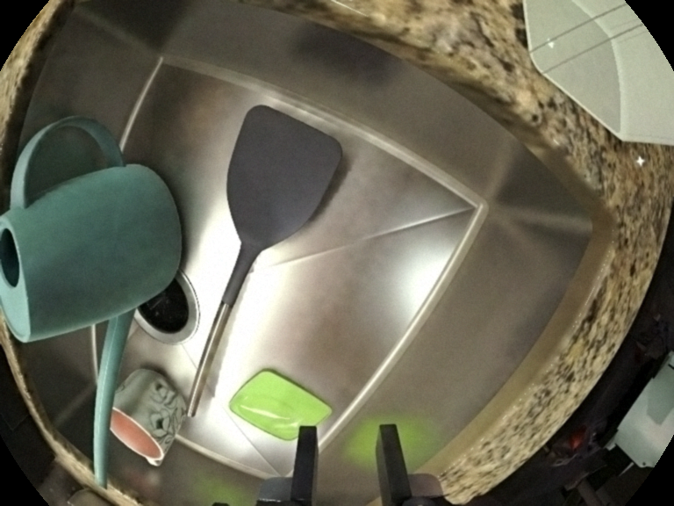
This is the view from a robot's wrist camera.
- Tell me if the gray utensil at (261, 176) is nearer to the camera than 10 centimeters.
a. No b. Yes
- a.
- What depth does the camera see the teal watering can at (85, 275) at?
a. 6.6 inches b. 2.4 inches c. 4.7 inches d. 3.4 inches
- c.
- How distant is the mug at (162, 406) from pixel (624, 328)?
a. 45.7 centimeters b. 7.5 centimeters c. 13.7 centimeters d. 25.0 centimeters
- a.
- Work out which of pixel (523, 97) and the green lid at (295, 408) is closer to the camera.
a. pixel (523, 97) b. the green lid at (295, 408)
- a.
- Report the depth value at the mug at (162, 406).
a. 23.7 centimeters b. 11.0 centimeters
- a.
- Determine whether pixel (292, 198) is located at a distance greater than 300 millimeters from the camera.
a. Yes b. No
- b.
